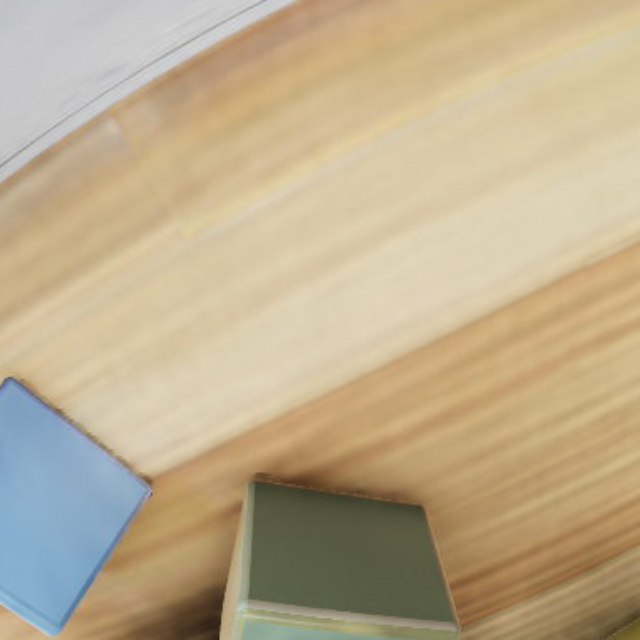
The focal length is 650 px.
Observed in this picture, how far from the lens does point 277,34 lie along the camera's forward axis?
3.02 inches

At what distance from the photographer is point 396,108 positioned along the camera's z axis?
81 millimetres

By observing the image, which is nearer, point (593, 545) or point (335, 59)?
point (335, 59)

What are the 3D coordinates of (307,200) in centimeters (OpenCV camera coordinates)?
(-0.2, -1.6, 8.5)

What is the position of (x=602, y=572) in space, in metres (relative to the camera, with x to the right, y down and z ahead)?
(0.056, 0.047, 0.111)

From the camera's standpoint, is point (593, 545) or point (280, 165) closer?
point (280, 165)

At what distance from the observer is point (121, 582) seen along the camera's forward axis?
4.15 inches

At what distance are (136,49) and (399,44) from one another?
0.039 m

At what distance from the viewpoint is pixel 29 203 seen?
82mm

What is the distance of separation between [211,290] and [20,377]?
0.033 m

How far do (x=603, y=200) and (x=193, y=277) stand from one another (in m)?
0.059

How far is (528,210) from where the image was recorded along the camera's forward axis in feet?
0.283

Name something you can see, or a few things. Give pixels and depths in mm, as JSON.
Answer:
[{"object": "blue block", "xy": [15, 469], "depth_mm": 86}]

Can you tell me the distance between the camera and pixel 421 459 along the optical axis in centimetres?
9.9

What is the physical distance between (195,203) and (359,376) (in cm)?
3.4

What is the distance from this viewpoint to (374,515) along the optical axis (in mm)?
95

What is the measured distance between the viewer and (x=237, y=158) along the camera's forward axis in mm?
82
